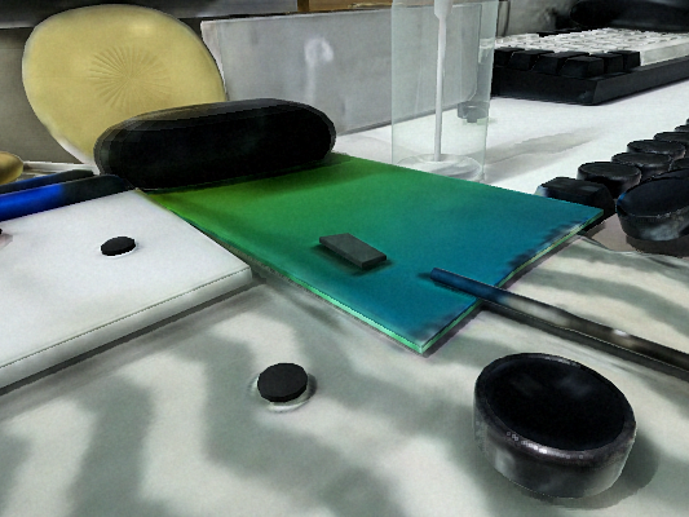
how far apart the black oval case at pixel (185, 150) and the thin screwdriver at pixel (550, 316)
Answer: approximately 116 millimetres
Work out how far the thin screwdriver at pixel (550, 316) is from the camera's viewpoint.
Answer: approximately 77 millimetres
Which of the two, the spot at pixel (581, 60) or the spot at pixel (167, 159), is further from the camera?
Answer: the spot at pixel (581, 60)
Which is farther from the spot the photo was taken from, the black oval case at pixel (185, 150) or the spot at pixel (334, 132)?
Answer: the spot at pixel (334, 132)
